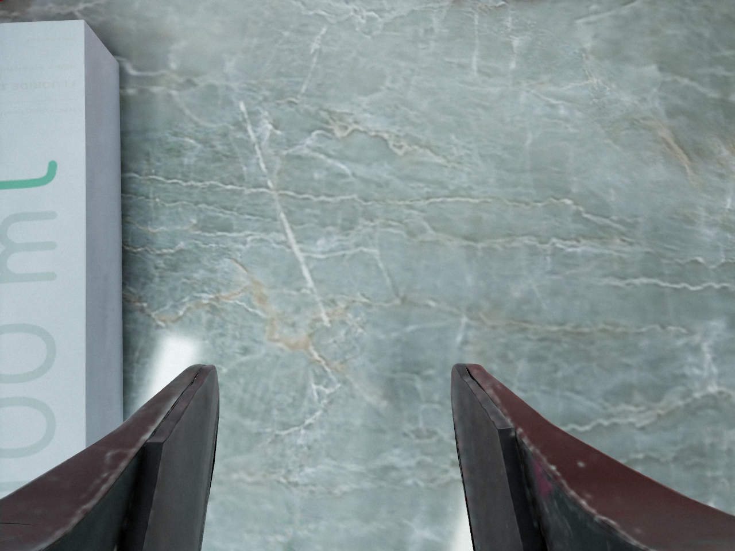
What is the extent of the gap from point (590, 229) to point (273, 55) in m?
0.14

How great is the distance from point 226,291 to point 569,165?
0.455 feet

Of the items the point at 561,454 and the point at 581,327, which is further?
the point at 581,327

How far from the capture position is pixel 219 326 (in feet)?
0.88

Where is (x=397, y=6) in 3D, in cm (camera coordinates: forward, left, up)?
(28.5, -1.2, 10.6)

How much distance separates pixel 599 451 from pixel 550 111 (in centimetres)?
21.1

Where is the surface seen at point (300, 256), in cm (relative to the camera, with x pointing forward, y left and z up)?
(27.2, 2.5, 0.7)

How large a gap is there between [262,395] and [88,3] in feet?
0.55

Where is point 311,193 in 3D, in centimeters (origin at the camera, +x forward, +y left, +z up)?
(27.5, 2.1, 3.1)

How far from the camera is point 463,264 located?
27.2cm

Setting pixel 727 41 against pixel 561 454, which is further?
pixel 727 41

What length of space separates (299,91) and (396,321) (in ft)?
0.32

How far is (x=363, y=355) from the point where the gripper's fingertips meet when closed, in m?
0.13

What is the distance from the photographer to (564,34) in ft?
0.93

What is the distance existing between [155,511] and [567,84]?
0.24 metres

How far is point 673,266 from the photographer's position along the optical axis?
0.894 ft

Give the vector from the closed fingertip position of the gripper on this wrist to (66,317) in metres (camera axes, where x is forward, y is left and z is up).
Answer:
(0.094, 0.089, 0.001)

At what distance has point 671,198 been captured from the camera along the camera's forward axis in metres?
0.28

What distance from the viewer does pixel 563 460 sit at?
89mm

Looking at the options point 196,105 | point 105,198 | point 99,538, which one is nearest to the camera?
point 99,538

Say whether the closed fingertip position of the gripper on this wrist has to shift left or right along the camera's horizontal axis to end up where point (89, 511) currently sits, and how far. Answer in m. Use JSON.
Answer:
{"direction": "left", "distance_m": 0.023}

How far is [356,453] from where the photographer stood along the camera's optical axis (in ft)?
0.86

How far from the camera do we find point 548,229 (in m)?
0.27

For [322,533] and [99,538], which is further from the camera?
[322,533]

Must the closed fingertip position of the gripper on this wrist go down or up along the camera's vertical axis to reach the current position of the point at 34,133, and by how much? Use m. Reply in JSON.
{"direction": "up", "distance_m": 0.061}

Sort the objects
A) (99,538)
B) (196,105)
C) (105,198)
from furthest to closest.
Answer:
(196,105) → (105,198) → (99,538)

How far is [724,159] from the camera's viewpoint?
278 millimetres
